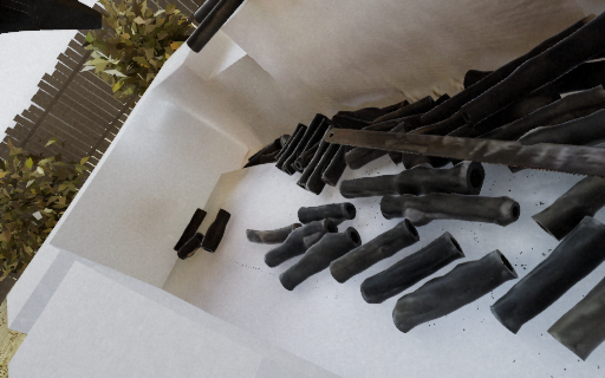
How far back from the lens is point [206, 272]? 34.0 cm
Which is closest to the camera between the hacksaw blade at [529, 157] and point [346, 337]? The hacksaw blade at [529, 157]
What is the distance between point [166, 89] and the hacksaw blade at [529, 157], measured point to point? 35.2 cm
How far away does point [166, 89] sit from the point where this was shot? 40.0 cm
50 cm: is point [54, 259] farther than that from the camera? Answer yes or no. No
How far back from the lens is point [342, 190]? 23.9 cm
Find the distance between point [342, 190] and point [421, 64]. 9.5 cm
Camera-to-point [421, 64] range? 24.2 cm
